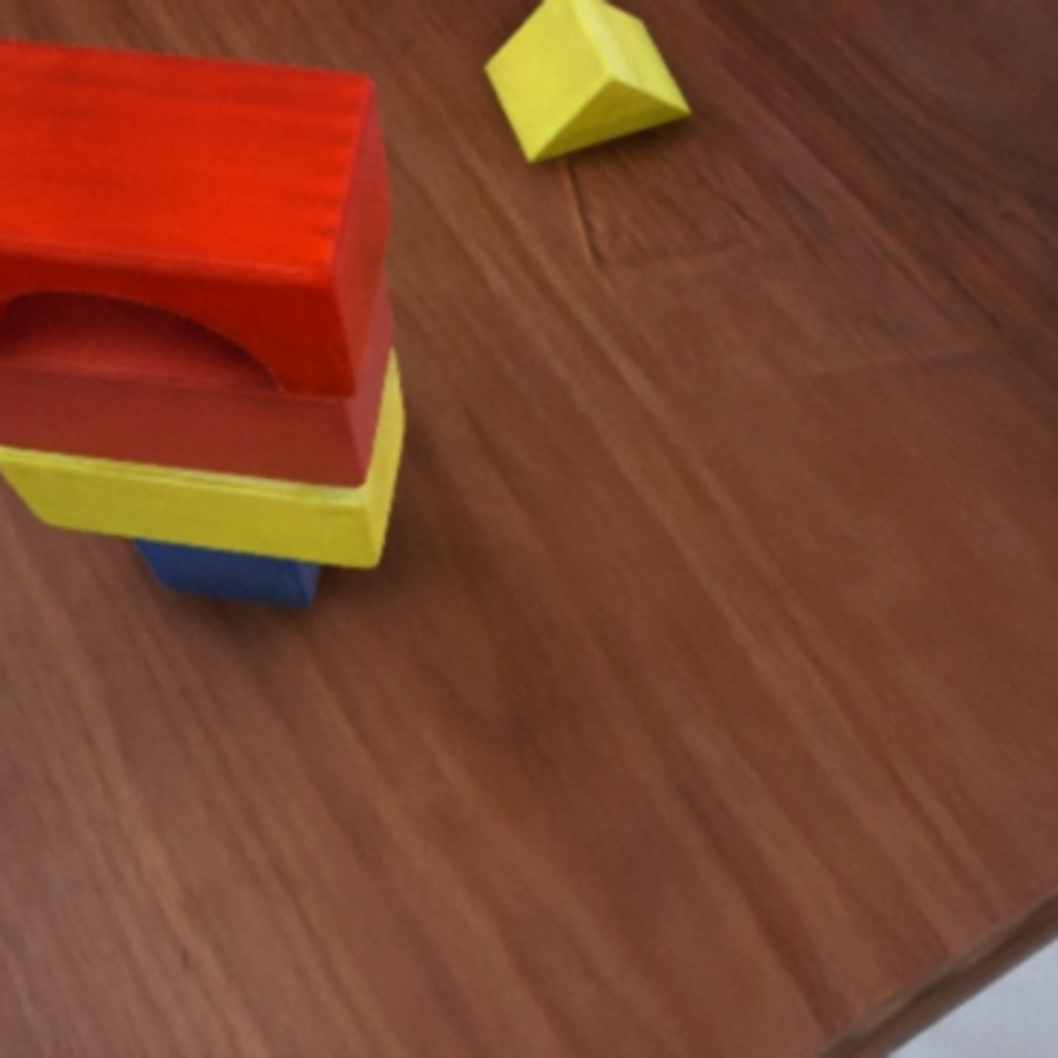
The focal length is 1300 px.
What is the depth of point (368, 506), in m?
0.202
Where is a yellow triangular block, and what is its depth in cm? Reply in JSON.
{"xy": [595, 48], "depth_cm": 28.2}
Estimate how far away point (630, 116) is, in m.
0.292
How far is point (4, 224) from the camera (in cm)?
14.6
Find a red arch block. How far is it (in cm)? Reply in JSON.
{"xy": [239, 239], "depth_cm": 14.4}
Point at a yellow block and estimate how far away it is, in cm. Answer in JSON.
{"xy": [110, 504], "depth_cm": 21.2}
